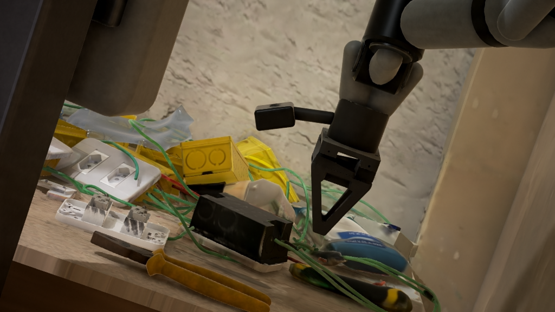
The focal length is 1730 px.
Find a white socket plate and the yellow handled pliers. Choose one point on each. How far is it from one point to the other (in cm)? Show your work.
White socket plate: pixel (129, 230), depth ≈ 191.2 cm
Yellow handled pliers: pixel (249, 301), depth ≈ 179.0 cm
Gap in the image plane ≈ 15.1 cm
Depth gap = 191.2 - 179.0 = 12.2 cm
Total distance = √(gap in the image plane² + depth gap²) = √(15.1² + 12.2²) = 19.4 cm
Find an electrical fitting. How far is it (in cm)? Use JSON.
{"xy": [232, 255], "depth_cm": 198.1}
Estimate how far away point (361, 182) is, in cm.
182.8
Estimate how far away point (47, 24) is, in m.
1.378
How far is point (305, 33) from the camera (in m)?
2.417
